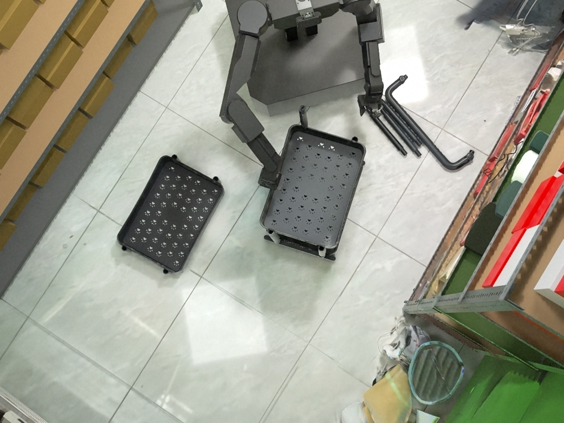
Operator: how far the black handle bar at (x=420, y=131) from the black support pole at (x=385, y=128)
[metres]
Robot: roughly 0.17 metres
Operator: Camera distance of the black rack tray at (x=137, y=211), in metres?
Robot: roughly 3.49 metres
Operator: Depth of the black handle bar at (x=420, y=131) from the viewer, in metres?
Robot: roughly 3.42 metres
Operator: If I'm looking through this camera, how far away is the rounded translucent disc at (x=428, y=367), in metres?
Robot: roughly 3.14 metres
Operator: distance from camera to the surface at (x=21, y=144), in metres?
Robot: roughly 3.00 metres
